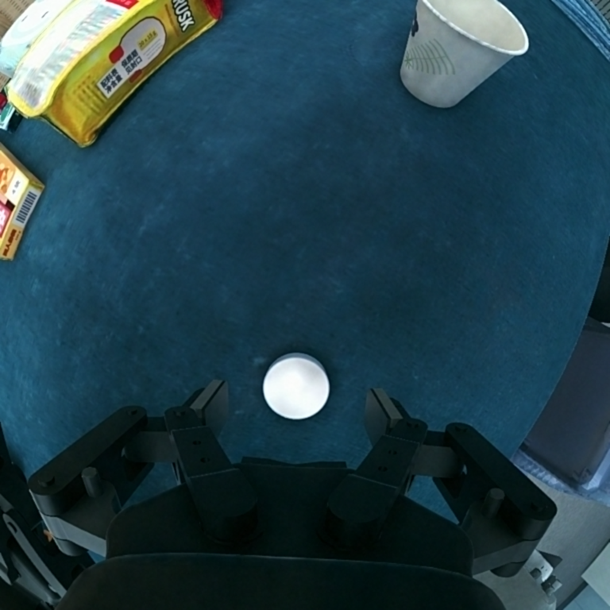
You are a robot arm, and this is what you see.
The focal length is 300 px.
Compared with the fingertips, the paper cup located at [445, 73] sits off to the side by 94 millimeters to the right.
Projected onto the approach axis, the distance from the fingertips to the yellow snack bag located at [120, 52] comes to 8 millimeters.
Relative to where the jaws point in the wrist view, the paper cup located at [445, 73] is 197 millimeters up.
The sideways and vertical offset from the gripper's axis to the yellow snack bag is 127 millimeters to the left and 229 millimeters up.
